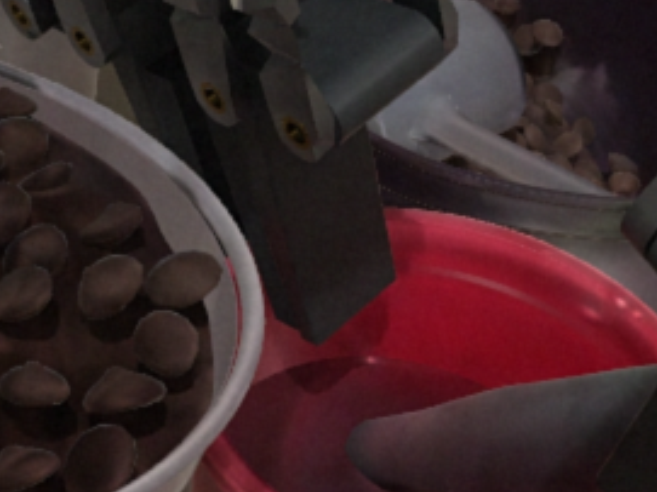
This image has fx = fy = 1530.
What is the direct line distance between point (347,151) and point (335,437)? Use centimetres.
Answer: 6.3
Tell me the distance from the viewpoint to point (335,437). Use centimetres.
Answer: 30.4
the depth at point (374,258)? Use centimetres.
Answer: 29.2
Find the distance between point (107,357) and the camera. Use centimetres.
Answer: 18.9
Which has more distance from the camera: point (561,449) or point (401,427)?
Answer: point (401,427)
